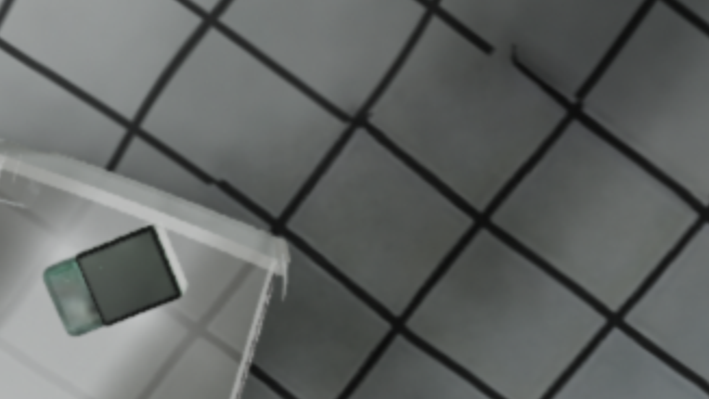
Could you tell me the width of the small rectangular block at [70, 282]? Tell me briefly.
For the small rectangular block at [70, 282], the width is 0.020 metres.
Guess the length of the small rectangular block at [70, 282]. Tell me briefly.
Taking its longest dimension, the small rectangular block at [70, 282] measures about 0.033 metres.
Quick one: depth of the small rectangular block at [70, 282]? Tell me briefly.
The small rectangular block at [70, 282] appears at a camera distance of 0.214 metres.
